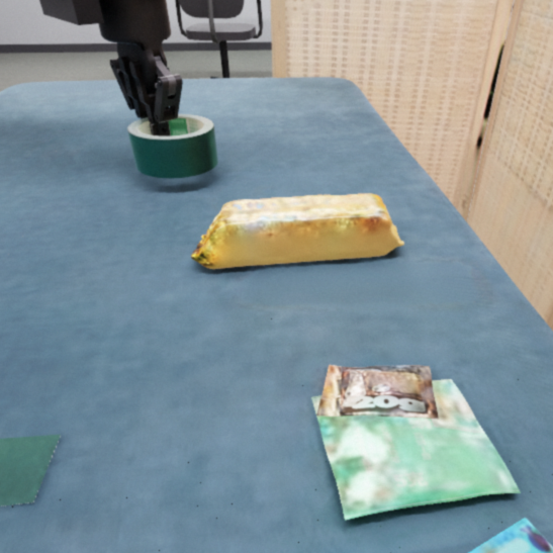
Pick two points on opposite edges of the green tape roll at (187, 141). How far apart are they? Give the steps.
Physical span: about 9.6 cm
Edge pixels: (132, 150), (216, 142)
Span in pixels = sqrt((216 - 132)^2 + (150 - 142)^2) = 84 px
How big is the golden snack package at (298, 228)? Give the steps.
Physical span: about 17.8 cm
Edge pixels: (202, 236), (392, 221)
Span in pixels = sqrt((392 - 202)^2 + (236 - 221)^2) = 191 px
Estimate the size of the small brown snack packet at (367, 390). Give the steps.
Physical span: about 7.3 cm
Edge pixels: (323, 389), (433, 392)
Span in pixels = sqrt((433 - 323)^2 + (392 - 389)^2) = 110 px
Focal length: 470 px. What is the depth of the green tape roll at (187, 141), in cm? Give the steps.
Depth = focal length * physical span / span in pixels = 470 * 9.6 / 84 = 53.7 cm
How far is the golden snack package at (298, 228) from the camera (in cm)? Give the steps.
Depth = focal length * physical span / span in pixels = 470 * 17.8 / 191 = 43.8 cm
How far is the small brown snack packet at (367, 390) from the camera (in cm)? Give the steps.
Depth = focal length * physical span / span in pixels = 470 * 7.3 / 110 = 31.2 cm
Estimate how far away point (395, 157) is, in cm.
67.0
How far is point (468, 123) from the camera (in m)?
1.117
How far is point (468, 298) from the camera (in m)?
0.406
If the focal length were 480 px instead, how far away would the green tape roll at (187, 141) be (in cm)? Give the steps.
Depth = focal length * physical span / span in pixels = 480 * 9.6 / 84 = 54.9 cm
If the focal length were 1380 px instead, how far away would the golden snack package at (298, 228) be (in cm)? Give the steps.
Depth = focal length * physical span / span in pixels = 1380 * 17.8 / 191 = 128.6 cm
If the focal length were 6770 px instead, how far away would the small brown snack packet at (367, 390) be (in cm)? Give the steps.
Depth = focal length * physical span / span in pixels = 6770 * 7.3 / 110 = 449.3 cm
